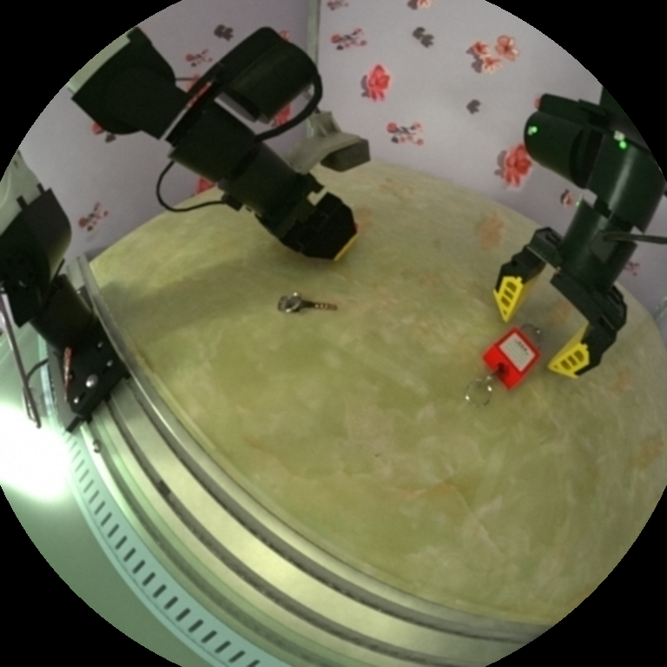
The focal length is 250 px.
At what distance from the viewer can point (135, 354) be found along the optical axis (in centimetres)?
18.2

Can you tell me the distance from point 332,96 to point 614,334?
2.806 feet

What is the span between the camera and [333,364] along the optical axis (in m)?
0.19

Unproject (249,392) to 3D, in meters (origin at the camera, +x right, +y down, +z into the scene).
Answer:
(-0.059, 0.042, 0.169)

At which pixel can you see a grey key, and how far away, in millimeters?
(294,307), 206 millimeters

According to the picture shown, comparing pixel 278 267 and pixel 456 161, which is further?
pixel 456 161

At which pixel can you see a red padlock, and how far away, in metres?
(514,359), 0.168 metres

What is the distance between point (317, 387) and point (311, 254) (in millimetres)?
119

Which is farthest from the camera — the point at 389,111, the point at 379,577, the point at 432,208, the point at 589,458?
the point at 389,111

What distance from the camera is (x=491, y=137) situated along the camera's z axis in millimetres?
390

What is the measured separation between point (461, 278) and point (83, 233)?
2.194 feet

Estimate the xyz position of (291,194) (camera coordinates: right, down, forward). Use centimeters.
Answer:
(-3.7, -12.1, 19.5)

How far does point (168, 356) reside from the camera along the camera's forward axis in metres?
0.18

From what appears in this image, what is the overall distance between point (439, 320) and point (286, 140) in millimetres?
737

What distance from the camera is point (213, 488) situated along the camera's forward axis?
13.3 centimetres

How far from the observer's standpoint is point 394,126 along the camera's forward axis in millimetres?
511

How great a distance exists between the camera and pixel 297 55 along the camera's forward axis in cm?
9.8

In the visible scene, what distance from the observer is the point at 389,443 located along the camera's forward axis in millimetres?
150

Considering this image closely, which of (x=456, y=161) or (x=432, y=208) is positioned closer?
(x=432, y=208)
